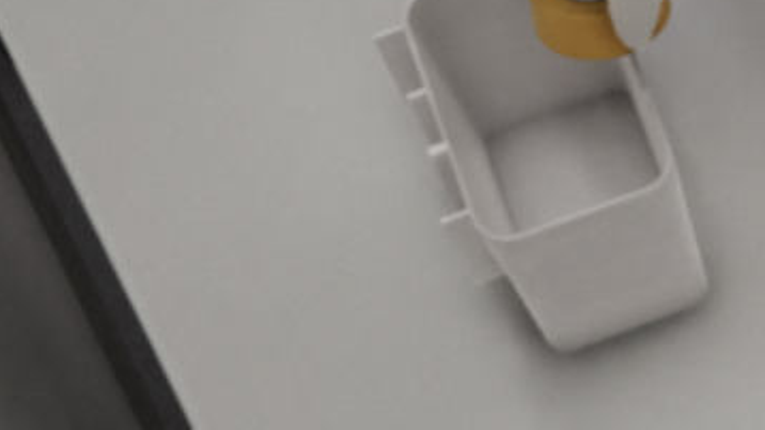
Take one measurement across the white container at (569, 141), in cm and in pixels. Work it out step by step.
True size ≈ 7.0 cm
Edge pixels: (445, 188), (655, 109)
Size in the image = √((655 - 445)² + (188 - 109)²) = 224 px
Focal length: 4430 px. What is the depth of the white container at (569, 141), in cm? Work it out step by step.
Distance from the camera = focal length × true size / size in the image = 4430 × 7.0 / 224 = 138.4 cm
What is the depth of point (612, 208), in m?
1.328
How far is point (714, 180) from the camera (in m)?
1.434
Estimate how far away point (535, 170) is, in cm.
144.7
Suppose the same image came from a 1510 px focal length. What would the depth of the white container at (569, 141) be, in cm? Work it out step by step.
Distance from the camera = focal length × true size / size in the image = 1510 × 7.0 / 224 = 47.2 cm
